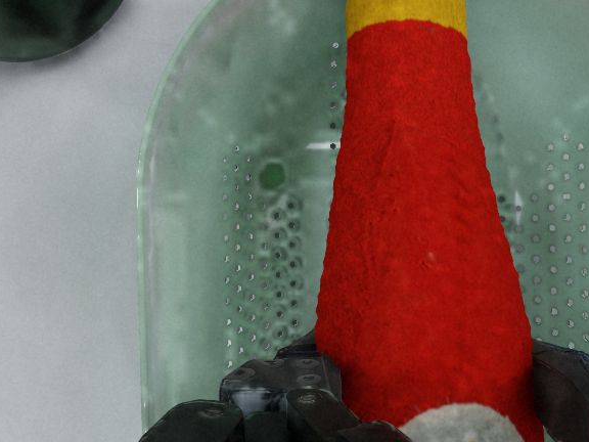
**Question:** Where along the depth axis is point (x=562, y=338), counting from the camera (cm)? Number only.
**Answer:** 22.9

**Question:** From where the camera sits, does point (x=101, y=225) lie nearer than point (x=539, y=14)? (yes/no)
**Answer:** no

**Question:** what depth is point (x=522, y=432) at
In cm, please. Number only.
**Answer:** 14.4

